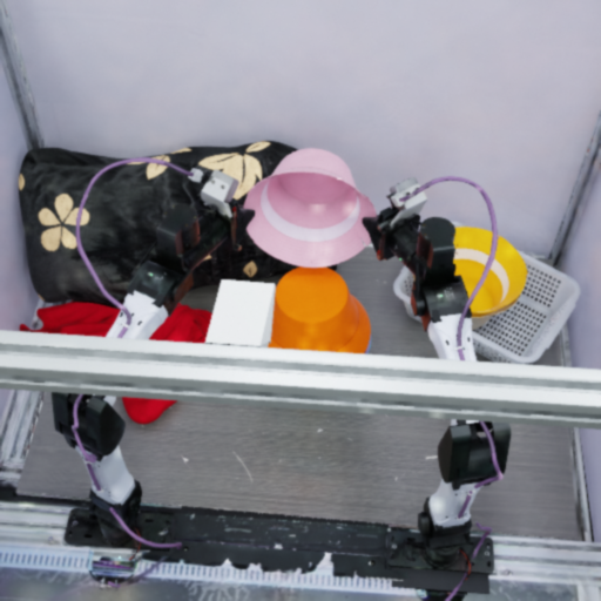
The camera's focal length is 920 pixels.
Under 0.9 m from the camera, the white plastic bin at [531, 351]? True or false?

false

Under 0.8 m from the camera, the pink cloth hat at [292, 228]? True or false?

false

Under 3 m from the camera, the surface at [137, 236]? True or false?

true

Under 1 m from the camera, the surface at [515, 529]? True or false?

false

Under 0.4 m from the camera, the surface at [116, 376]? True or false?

false

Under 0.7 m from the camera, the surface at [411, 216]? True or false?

false

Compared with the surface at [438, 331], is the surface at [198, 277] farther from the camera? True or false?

true

